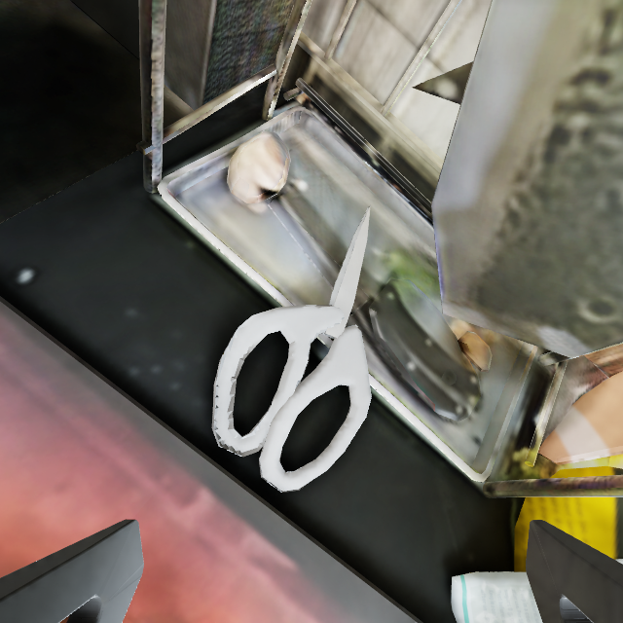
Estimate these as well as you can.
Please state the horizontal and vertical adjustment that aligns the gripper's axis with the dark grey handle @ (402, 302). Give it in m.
right 0.041 and up 0.019
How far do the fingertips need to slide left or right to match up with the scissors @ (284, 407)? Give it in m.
left 0.036
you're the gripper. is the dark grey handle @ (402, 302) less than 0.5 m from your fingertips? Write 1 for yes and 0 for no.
1
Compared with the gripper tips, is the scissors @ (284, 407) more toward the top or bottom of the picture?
top
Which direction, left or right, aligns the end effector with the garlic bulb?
left
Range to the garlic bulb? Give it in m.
0.270
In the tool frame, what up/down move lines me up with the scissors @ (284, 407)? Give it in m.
down 0.026
